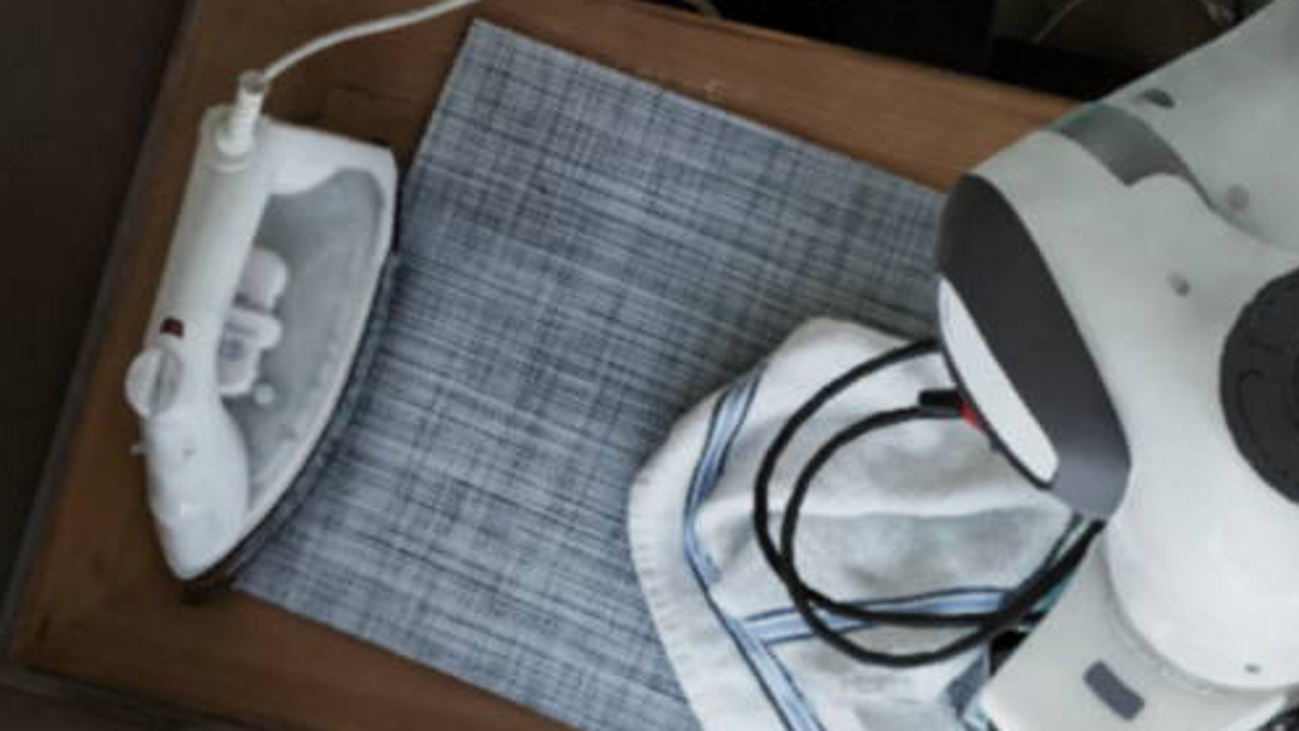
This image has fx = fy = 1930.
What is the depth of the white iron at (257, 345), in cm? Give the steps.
Real span: about 24.4 cm
Endpoints: (187, 591), (320, 131)
Apparent span = sqrt((320 - 187)^2 + (591 - 131)^2) = 479 px
Distance = focal length * real span / apparent span = 1930 * 24.4 / 479 = 98.3 cm
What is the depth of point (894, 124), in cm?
101.7
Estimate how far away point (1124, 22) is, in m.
1.65
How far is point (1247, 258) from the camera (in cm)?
51.4
